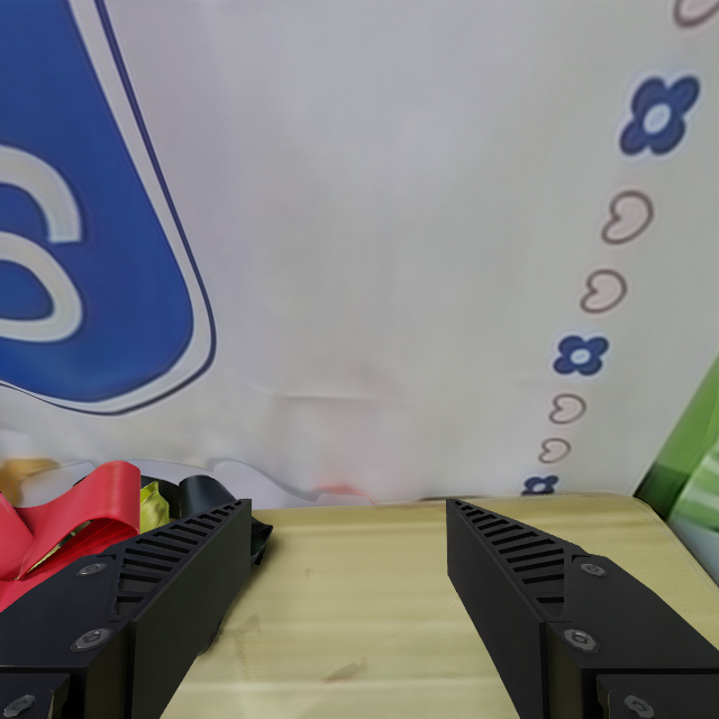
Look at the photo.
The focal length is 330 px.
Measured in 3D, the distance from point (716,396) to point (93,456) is 53.5 cm.
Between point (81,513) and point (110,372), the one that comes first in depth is point (81,513).
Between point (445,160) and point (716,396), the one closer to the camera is point (445,160).
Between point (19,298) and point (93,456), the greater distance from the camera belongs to point (93,456).
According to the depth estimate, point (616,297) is 21.2 cm from the camera.
